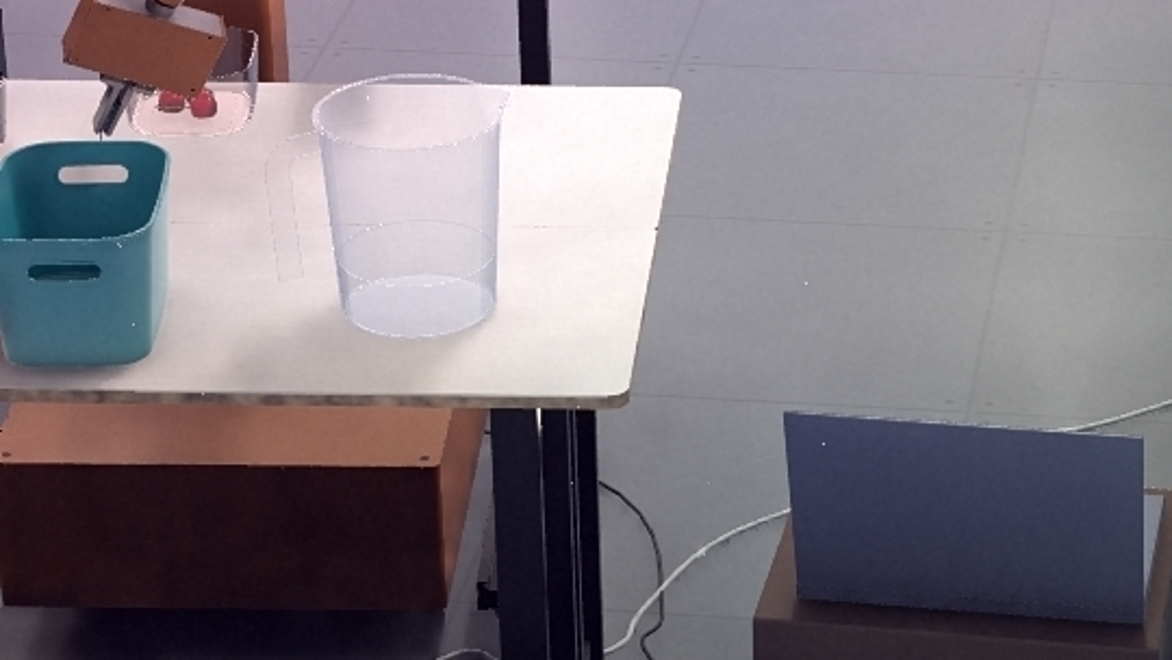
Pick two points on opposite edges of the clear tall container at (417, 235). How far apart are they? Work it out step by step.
Physical span ≈ 27.5 cm
Opposite edges: (372, 334), (394, 76)
Span in pixels = sqrt((394 - 372)^2 + (334 - 76)^2) = 259 px
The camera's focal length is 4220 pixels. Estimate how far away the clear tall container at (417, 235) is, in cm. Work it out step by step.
Depth = focal length * physical span / span in pixels = 4220 * 27.5 / 259 = 448.1 cm
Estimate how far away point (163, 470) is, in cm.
520.0
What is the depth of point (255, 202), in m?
4.655
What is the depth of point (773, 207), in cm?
650.9
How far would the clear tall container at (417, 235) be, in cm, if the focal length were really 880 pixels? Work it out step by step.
Depth = focal length * physical span / span in pixels = 880 * 27.5 / 259 = 93.4 cm
